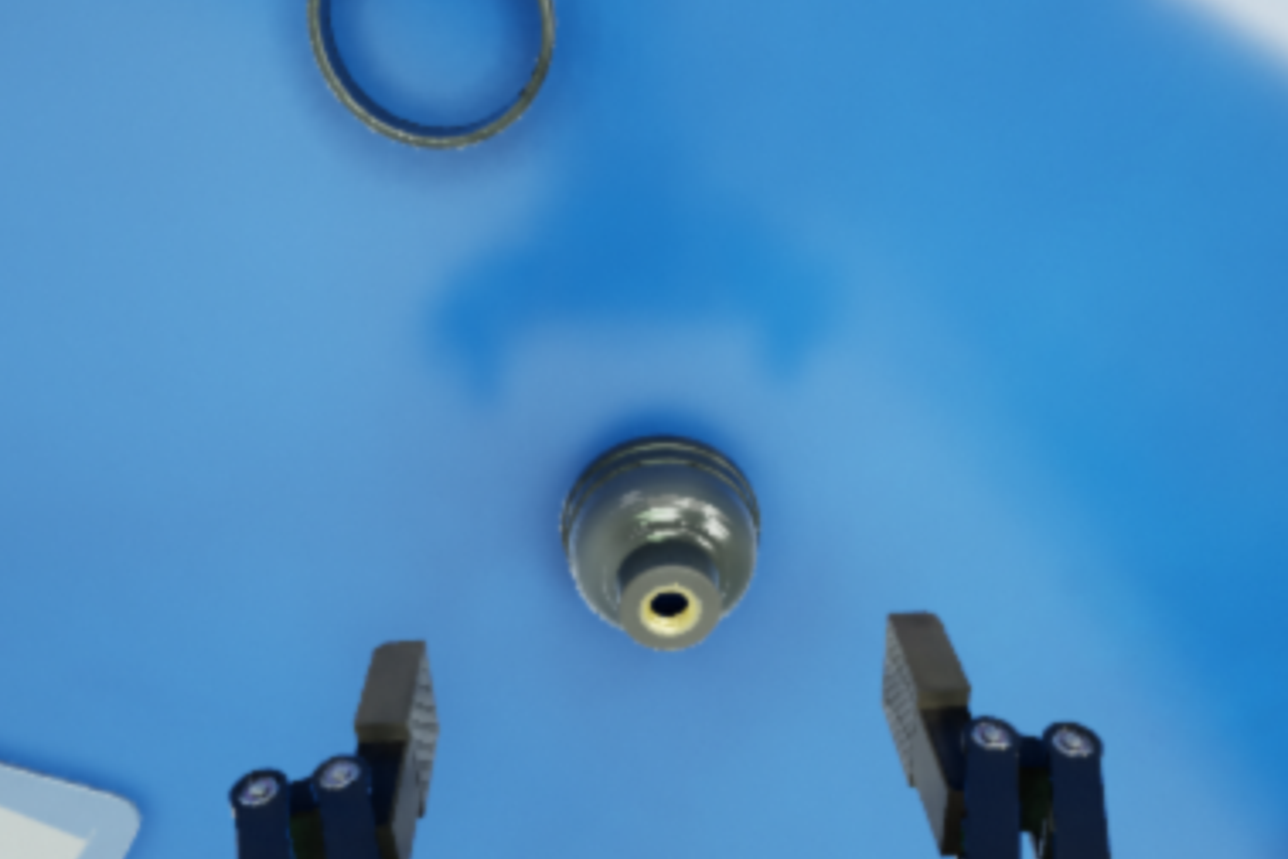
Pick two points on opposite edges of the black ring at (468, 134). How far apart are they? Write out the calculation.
Actual size ≈ 4.0 cm
Edges: (306, 20), (555, 20)
Apparent size = 555 − 306 = 249 px
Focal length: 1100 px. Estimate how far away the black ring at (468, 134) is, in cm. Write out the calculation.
Distance from the camera = focal length × actual size / apparent size = 1100 × 4.0 / 249 = 17.7 cm
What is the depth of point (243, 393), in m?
0.21
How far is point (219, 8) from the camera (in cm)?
18.4
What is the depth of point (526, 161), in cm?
19.8
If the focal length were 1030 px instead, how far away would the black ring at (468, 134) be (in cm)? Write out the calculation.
Distance from the camera = focal length × actual size / apparent size = 1030 × 4.0 / 249 = 16.5 cm
